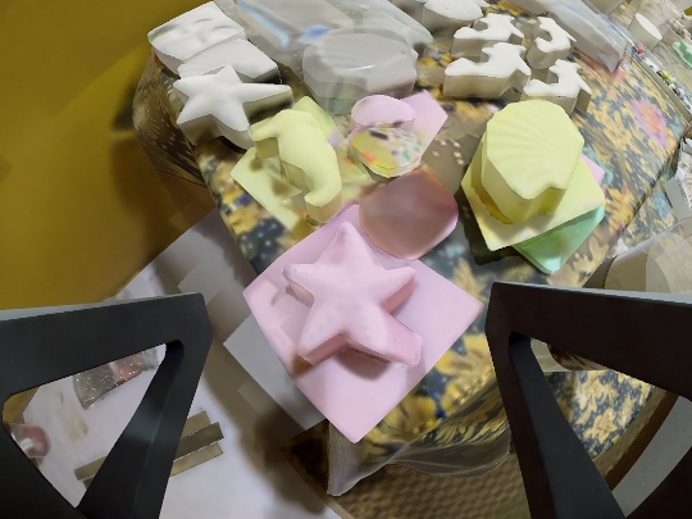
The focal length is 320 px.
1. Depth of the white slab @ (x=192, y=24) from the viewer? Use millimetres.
188 mm
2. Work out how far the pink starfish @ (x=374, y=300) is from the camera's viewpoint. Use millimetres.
122 mm
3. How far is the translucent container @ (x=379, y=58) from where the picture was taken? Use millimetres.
156 mm
